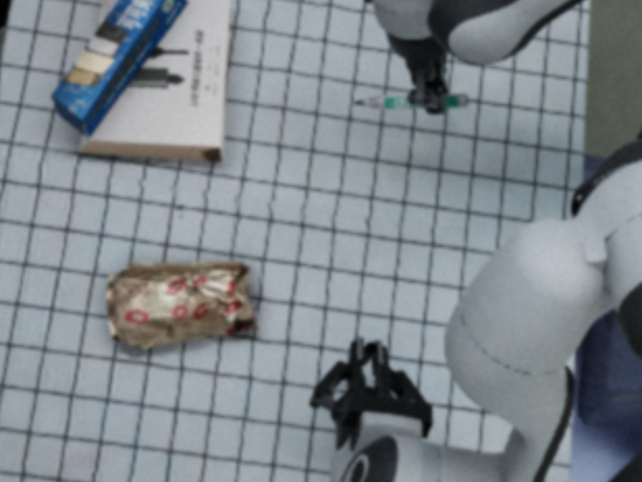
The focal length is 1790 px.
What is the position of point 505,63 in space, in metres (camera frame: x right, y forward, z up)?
(0.228, 2.204, 0.219)

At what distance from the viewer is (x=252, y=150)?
214.3 cm

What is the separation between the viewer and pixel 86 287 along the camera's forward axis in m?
2.074

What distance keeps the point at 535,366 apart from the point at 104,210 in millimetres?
730

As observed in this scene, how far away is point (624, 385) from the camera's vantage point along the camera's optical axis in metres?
2.279

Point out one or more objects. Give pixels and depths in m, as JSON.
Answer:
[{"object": "white cardboard box", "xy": [173, 90], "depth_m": 2.111}, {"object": "gold foil snack bag", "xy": [185, 312], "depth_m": 2.036}, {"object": "blue long box", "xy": [79, 100], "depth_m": 2.048}]

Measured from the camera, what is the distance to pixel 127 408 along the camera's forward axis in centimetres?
203.1

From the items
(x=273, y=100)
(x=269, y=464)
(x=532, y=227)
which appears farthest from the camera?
(x=273, y=100)

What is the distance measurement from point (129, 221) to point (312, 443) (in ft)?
1.105

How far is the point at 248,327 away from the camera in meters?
2.059

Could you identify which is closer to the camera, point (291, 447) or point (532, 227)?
point (532, 227)

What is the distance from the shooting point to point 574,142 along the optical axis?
217.7 centimetres

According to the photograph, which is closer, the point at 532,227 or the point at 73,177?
the point at 532,227

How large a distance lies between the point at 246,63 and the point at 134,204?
0.225 metres

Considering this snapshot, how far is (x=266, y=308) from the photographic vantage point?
208.1 centimetres

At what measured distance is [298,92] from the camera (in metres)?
2.171

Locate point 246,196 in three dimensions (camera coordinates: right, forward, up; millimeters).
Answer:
(-88, 2122, 52)

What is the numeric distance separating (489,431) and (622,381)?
0.994 feet
